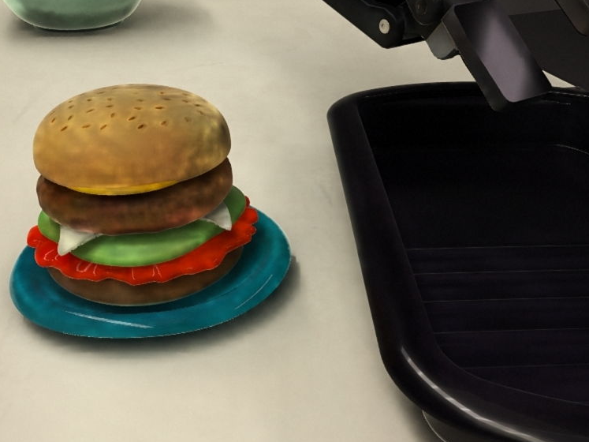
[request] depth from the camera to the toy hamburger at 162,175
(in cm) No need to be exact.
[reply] 21
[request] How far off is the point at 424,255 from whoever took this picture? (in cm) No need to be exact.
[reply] 27
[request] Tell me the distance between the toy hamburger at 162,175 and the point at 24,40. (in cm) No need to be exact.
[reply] 40
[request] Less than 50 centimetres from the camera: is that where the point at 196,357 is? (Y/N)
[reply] Y.
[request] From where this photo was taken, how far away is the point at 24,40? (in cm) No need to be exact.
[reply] 55
